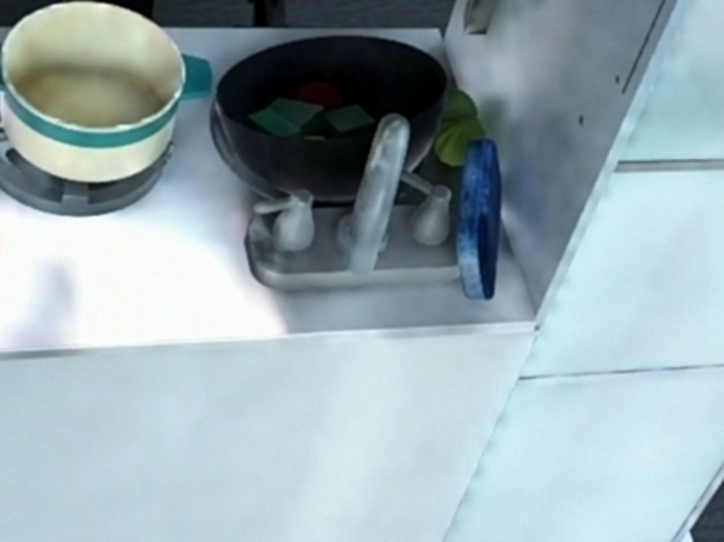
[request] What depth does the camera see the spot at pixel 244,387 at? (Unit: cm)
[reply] about 118 cm
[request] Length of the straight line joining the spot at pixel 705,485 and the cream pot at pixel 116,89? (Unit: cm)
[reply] about 63 cm
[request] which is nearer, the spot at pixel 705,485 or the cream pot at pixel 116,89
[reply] the cream pot at pixel 116,89
